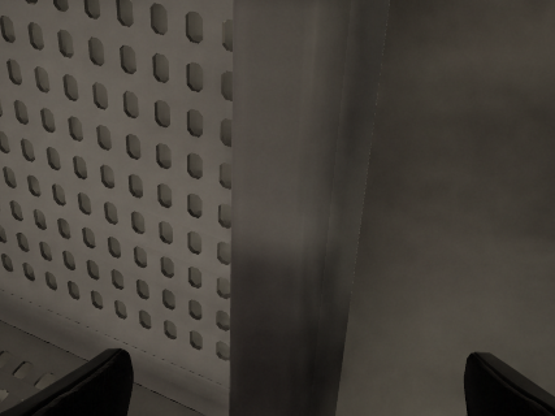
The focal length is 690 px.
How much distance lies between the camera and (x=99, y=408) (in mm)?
128

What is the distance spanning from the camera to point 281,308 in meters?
0.072

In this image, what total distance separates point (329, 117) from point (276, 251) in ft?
0.052

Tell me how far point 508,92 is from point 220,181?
0.089 meters

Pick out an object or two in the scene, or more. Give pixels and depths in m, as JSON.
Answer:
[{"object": "white plastic basket", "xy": [307, 125], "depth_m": 0.060}]

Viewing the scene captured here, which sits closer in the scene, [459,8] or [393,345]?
[459,8]

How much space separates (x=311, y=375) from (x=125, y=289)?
0.189m

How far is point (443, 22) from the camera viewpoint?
0.160 metres

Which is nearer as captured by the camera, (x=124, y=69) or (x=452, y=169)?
(x=452, y=169)

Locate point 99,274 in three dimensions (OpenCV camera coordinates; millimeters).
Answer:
(-67, 25, 259)

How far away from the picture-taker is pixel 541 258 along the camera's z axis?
0.177 m

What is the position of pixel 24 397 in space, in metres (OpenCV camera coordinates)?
(-0.098, 0.073, 0.264)

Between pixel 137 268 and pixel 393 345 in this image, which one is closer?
pixel 393 345

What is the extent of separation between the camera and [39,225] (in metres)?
0.263

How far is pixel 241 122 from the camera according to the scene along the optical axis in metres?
0.063

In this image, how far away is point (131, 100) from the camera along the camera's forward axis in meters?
0.214

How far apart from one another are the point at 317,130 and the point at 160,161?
0.539 ft

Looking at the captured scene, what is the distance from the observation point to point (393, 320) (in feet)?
0.683
